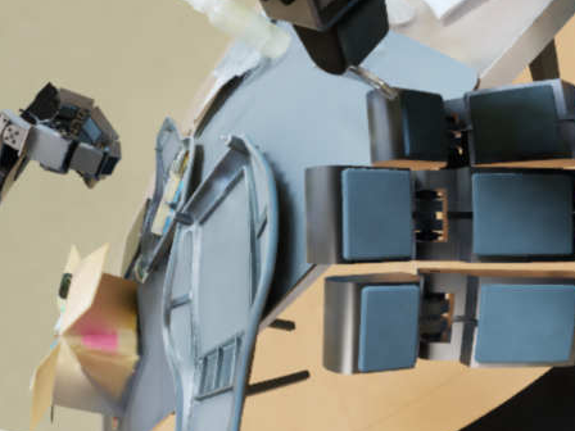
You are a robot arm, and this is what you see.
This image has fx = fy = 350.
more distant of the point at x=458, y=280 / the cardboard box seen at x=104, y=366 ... the cardboard box seen at x=104, y=366
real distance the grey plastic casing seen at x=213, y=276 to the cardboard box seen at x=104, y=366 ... 24.9 centimeters
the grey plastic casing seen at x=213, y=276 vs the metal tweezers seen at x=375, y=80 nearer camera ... the metal tweezers
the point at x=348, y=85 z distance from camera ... 21.5 centimeters
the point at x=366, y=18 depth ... 8.8 centimeters
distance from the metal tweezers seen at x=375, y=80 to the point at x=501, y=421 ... 42.4 centimeters
